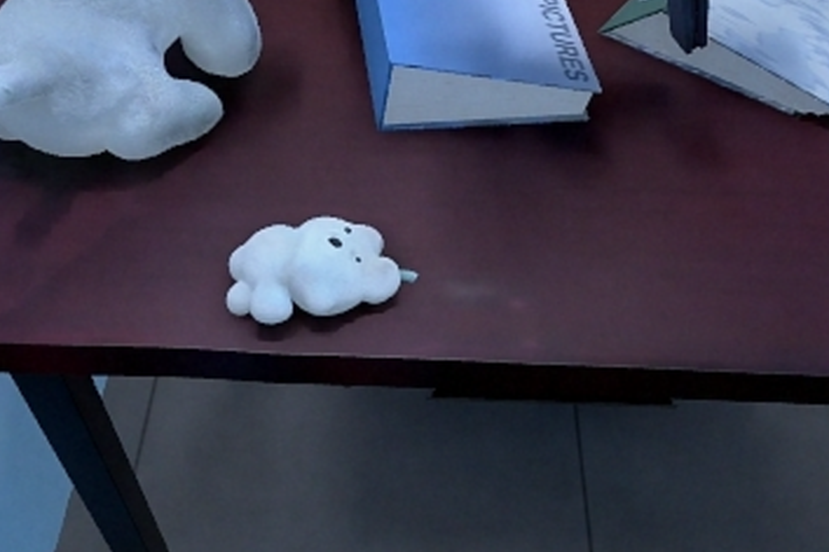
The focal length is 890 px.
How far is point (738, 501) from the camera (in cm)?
119.9
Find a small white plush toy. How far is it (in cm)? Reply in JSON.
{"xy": [300, 265], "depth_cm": 39.7}
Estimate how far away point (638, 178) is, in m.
0.482
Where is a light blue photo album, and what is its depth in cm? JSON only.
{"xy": [464, 47], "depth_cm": 48.4}
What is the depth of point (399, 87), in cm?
47.5
